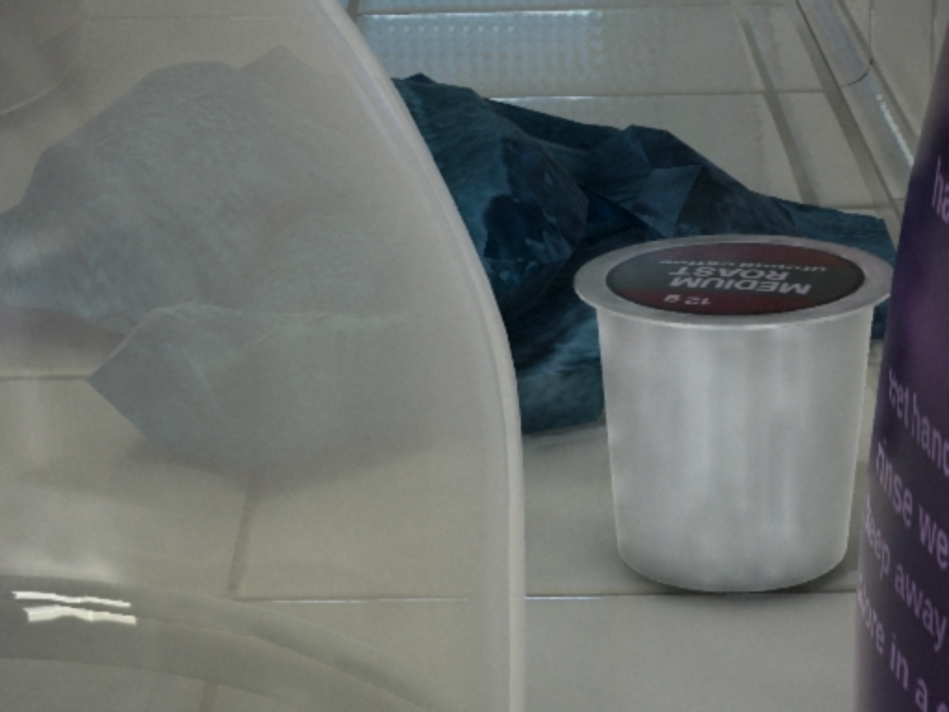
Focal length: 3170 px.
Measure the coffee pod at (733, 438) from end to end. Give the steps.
Real size ≈ 5.8 cm
Opposite edges: (733, 235), (733, 591)
Size in the image = 591 - 235 = 356 px
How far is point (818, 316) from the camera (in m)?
0.466
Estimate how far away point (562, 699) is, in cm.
44.9
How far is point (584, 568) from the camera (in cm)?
49.7
